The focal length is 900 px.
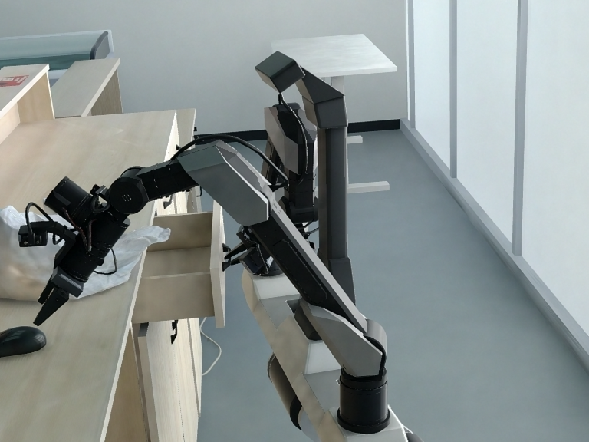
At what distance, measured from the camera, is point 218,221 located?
81.16 inches

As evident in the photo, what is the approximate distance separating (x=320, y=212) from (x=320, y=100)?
0.24m

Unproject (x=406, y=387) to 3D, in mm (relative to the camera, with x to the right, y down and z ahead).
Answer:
(401, 593, 3205)

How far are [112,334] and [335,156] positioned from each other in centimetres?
51.9

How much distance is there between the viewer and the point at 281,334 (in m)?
1.87

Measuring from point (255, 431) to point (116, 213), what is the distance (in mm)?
1765

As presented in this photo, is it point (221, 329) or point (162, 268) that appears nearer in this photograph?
point (162, 268)

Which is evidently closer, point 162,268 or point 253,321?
point 162,268

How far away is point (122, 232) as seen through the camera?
1426 millimetres

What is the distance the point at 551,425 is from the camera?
115.16 inches

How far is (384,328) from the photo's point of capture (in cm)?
364.6

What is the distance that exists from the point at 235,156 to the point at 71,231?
12.81 inches

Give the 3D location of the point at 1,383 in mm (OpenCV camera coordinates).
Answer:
(-448, 248, 1371)

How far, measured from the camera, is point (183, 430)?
2.47m

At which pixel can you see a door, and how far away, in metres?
[159,377], 2.004 metres

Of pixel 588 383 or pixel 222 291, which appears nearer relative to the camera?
pixel 222 291

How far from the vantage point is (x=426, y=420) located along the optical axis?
2999mm

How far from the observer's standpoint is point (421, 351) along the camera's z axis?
3.44m

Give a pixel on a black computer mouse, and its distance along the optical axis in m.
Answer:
(23, 341), 1.450 m
